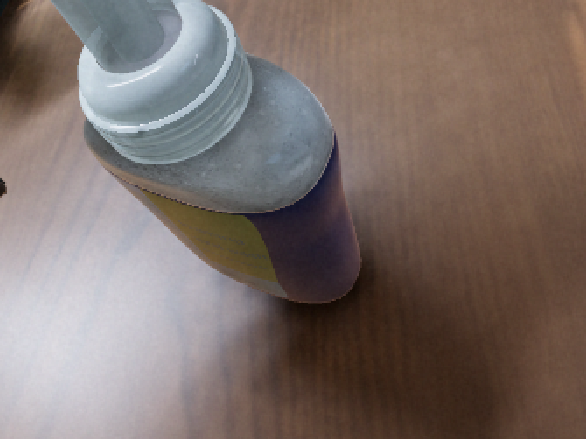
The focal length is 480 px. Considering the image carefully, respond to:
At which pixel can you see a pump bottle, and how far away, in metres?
(275, 156), 0.117 metres

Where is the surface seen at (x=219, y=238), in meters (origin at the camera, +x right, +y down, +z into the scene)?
(-0.024, 0.006, 0.150)

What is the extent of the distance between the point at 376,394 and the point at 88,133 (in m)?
0.138

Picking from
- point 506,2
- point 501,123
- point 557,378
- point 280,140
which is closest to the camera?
point 280,140

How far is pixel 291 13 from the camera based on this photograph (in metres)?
0.288

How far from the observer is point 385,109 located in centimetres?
24.3

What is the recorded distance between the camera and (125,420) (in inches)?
7.87

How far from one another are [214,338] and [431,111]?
0.146 m

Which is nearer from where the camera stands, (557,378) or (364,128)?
(557,378)

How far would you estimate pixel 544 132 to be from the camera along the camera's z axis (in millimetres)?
220

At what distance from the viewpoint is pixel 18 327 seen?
230mm

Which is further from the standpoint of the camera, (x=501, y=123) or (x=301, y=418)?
(x=501, y=123)

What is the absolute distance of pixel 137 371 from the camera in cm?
20.8

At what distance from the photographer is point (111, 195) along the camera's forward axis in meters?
0.255

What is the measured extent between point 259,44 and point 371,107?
8.5 centimetres

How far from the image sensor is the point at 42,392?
21.2 centimetres

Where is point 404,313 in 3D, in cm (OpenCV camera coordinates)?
(4.2, 3.7, 19.8)
